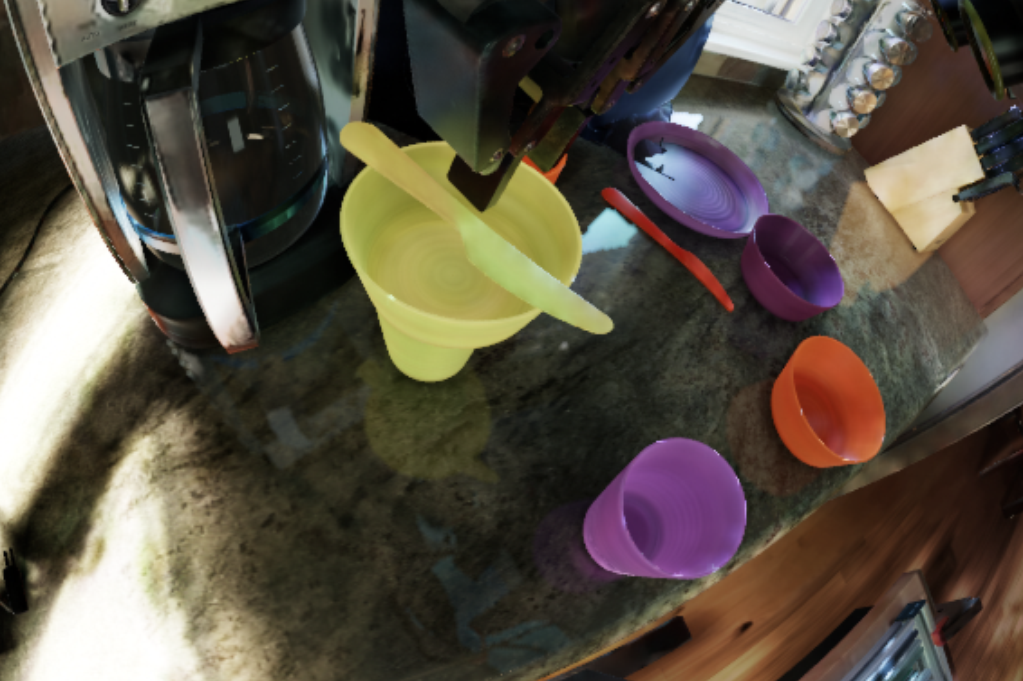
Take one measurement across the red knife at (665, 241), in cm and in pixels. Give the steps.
Actual size: about 16.6 cm
Endpoints: (606, 188), (731, 301)
Size in pixels = sqrt((731 - 606)^2 + (301 - 188)^2) = 169 px
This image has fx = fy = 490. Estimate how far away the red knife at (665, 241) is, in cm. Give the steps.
Distance = focal length * actual size / size in pixels = 490 * 16.6 / 169 = 48.1 cm
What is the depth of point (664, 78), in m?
0.529
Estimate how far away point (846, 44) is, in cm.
62.2
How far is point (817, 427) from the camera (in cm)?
38.5
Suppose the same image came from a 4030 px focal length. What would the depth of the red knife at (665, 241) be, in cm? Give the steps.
Distance = focal length * actual size / size in pixels = 4030 * 16.6 / 169 = 395.8 cm
